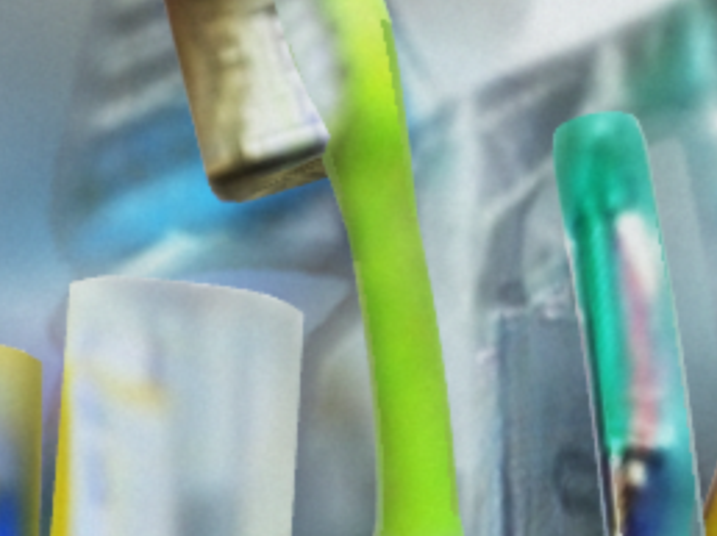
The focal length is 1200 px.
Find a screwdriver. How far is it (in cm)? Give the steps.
Location: (615, 262)
Edges: (586, 367), (683, 354)
Apparent span = sqrt((683 - 586)^2 + (367 - 354)^2) = 98 px
True span ≈ 1.3 cm
Depth = focal length * true span / apparent span = 1200 * 1.3 / 98 = 15.9 cm
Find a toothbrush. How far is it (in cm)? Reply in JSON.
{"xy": [270, 109], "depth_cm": 10.9}
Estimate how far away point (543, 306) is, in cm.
17.7
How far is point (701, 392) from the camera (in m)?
0.180
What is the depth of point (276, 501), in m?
0.155
